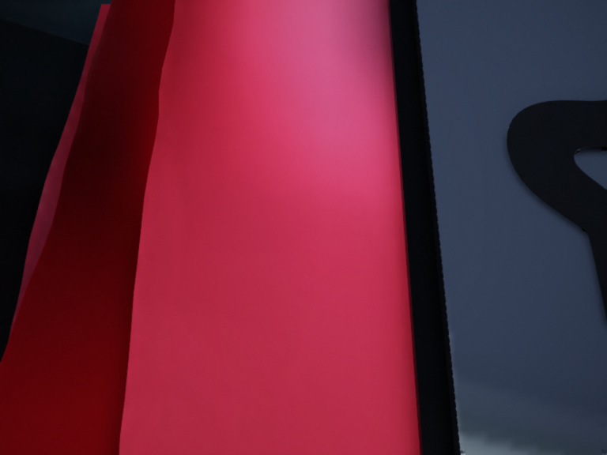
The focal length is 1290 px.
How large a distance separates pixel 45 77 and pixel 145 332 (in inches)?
7.55

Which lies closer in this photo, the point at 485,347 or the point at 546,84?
the point at 485,347

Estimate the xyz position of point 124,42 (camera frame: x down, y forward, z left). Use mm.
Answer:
(-46, 316, 44)

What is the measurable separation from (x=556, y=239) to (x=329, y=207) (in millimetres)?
49

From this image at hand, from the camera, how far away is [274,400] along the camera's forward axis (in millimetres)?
234

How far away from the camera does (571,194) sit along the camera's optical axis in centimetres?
28.4

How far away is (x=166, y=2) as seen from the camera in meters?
0.329

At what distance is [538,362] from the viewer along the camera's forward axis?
248mm

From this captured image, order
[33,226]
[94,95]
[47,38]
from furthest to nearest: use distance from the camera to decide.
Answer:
[47,38] > [33,226] > [94,95]

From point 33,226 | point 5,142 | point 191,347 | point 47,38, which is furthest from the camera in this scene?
point 47,38

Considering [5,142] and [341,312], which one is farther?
[5,142]

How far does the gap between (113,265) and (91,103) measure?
0.049 metres

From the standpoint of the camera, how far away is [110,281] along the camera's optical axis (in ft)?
0.864

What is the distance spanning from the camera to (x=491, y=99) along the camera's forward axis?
300 millimetres

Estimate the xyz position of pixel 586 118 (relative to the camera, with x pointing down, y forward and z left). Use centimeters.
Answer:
(-2.6, 30.4, -6.7)

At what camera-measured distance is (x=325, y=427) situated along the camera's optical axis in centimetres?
23.2

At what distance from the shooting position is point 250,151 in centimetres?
27.6

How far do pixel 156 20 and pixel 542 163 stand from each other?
0.104 m

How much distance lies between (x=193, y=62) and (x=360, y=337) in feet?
0.267

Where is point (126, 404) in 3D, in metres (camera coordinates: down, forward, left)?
(0.031, 0.228, 0.031)

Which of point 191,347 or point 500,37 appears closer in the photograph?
point 191,347

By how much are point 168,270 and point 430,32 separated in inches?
3.97

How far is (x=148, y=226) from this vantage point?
257 mm
